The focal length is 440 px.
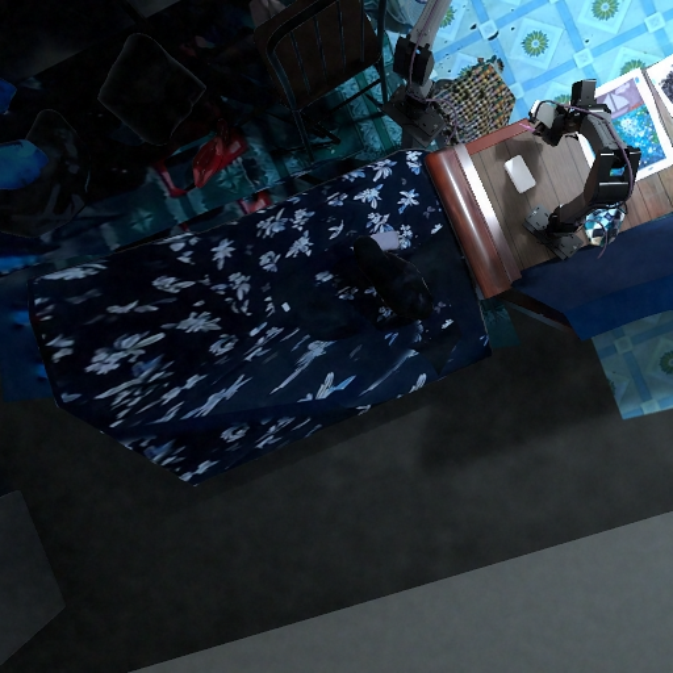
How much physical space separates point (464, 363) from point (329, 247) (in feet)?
2.067

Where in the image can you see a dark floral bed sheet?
(292, 301)

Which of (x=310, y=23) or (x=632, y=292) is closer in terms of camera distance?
(x=632, y=292)

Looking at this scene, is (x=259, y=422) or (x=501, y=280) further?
(x=259, y=422)

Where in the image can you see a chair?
[326,49]

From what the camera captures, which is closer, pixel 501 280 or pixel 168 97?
pixel 501 280

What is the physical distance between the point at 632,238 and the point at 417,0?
1.163 m

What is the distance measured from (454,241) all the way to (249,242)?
0.736m

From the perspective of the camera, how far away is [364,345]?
157.6 cm

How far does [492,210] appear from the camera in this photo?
5.002ft

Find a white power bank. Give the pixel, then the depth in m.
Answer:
(515, 172), 1.496 m

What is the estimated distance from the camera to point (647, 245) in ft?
4.321

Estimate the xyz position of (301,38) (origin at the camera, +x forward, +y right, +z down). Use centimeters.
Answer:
(144.3, -11.4, -97.7)

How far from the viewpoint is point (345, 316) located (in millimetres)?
1578

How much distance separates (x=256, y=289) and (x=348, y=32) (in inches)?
35.42

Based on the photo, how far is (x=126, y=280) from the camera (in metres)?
1.699

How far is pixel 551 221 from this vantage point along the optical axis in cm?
136.9

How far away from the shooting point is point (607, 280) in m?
1.191

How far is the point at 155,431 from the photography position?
67.37 inches

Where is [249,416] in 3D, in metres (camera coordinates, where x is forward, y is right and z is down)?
(1.652, -0.328, 0.299)
